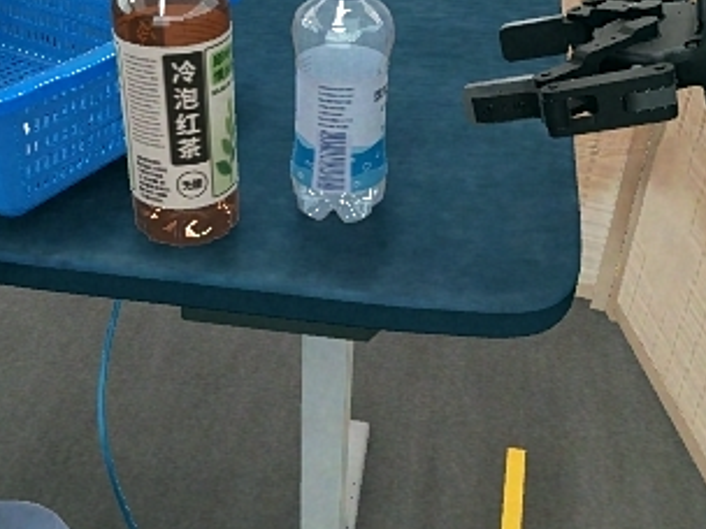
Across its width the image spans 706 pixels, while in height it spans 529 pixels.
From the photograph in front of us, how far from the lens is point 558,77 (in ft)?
1.506

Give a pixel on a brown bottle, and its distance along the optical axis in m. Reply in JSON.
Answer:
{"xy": [189, 117], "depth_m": 0.504}

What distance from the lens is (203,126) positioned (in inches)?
20.12

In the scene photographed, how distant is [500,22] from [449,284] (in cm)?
43.4

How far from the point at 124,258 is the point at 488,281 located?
219 millimetres

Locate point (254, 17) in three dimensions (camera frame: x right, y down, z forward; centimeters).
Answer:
(-9.6, -24.1, 88.5)

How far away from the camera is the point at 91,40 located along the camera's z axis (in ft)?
2.433

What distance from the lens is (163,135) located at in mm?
508

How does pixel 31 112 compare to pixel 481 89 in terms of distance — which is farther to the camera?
pixel 31 112

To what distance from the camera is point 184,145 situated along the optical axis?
0.513 m

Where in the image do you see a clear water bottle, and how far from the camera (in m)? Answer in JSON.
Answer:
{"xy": [347, 17], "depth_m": 0.513}

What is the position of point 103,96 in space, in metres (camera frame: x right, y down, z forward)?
(-0.161, -0.109, 0.581)

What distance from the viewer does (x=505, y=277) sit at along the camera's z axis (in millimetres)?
548

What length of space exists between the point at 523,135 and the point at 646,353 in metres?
1.064

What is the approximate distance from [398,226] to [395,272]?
5.1 centimetres

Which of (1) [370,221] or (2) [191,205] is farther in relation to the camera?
(1) [370,221]

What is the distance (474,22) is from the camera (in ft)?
2.912

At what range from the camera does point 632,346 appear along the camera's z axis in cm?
171.2

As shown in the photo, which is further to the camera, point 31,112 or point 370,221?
point 370,221
